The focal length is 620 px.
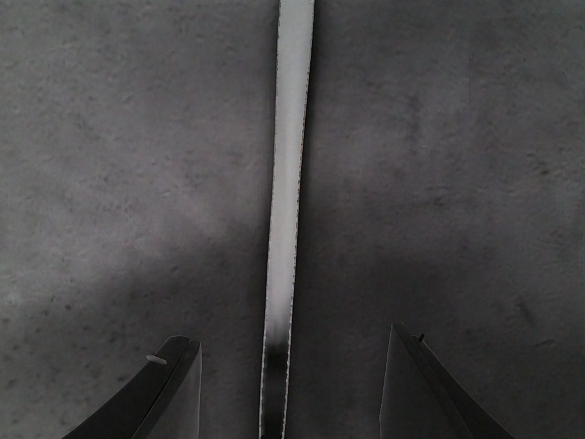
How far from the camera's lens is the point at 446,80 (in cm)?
16.6

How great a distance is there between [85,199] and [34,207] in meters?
0.013

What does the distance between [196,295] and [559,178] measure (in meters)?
0.099

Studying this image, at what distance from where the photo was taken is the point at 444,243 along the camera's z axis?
160 mm

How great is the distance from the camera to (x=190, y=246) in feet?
0.520

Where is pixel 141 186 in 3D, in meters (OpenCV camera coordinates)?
(-0.039, -0.009, 0.160)

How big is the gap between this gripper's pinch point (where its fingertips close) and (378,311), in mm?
43

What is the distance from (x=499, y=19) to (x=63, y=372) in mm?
147

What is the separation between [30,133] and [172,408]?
9.9 centimetres

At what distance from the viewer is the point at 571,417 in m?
0.155

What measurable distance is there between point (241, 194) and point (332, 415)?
0.197ft

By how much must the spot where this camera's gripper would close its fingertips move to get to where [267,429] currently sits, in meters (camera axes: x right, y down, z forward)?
(-0.005, 0.019, 0.021)

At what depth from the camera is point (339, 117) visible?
0.164 meters

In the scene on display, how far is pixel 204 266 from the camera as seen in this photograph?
0.518 feet

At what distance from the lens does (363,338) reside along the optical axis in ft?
0.513

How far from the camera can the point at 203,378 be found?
0.506 feet

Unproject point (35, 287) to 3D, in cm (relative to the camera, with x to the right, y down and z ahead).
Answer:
(-6.5, 1.7, 15.6)

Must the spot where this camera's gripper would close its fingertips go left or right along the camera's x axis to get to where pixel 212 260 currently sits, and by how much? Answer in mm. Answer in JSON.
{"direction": "left", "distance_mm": 20}

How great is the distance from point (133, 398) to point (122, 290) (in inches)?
2.70

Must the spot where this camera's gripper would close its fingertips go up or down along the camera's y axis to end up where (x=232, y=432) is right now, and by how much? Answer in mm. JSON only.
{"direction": "down", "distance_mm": 23}

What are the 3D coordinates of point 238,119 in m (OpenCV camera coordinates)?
(-0.014, -0.026, 0.163)

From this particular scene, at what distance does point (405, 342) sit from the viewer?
11.0 centimetres
